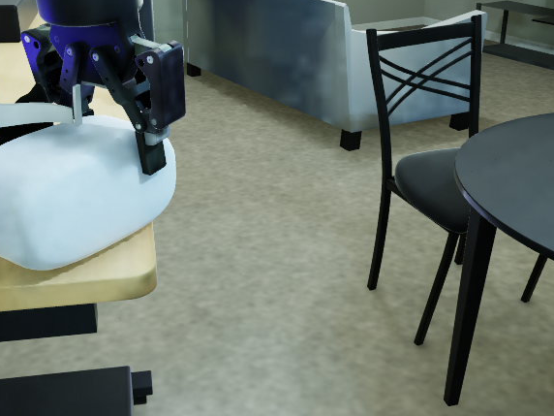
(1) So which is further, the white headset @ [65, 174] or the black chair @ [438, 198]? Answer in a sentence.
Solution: The farther one is the black chair.
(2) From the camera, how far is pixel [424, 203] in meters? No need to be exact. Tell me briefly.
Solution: Approximately 2.1 metres.
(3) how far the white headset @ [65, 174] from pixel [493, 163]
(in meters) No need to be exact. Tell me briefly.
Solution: Roughly 1.3 metres in a straight line.
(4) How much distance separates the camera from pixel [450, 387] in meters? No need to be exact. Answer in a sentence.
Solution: Its depth is about 2.0 metres.
